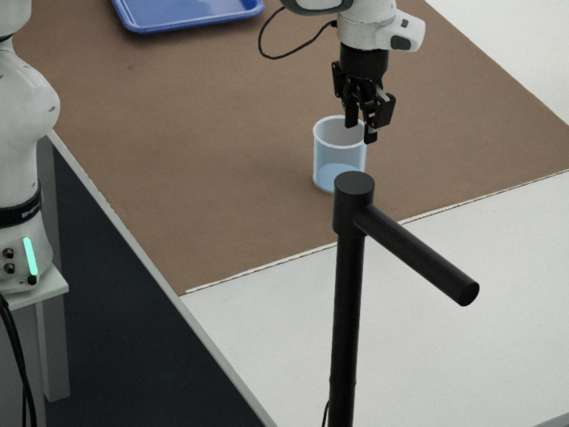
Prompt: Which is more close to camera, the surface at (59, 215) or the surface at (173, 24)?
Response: The surface at (173, 24).

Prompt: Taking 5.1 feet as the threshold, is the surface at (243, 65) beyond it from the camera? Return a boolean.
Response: True

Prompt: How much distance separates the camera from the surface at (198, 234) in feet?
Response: About 9 feet.

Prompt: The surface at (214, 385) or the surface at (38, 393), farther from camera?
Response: The surface at (214, 385).

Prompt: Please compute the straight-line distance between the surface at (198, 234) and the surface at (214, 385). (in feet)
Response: About 3 feet.

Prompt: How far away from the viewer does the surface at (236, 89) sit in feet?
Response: About 10 feet.

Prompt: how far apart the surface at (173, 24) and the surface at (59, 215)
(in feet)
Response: About 3 feet.

